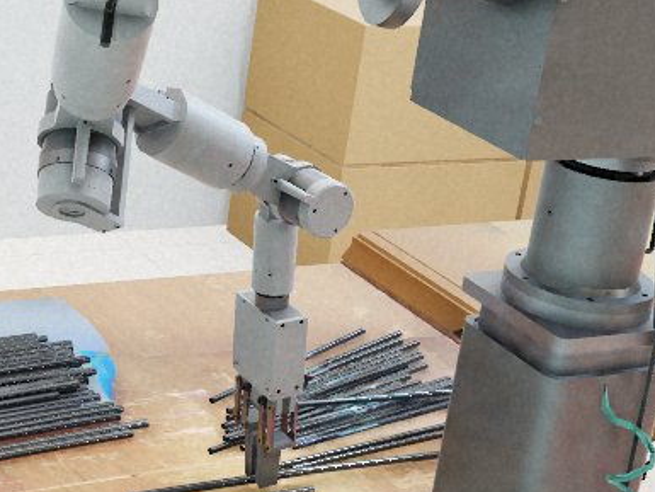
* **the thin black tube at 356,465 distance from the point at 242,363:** 0.2 m.
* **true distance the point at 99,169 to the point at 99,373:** 0.7 m.
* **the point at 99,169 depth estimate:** 1.5 m.
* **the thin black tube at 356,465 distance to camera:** 2.0 m.
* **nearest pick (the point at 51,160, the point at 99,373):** The point at 51,160.
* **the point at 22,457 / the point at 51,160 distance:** 0.5 m.
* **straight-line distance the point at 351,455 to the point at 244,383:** 0.2 m.
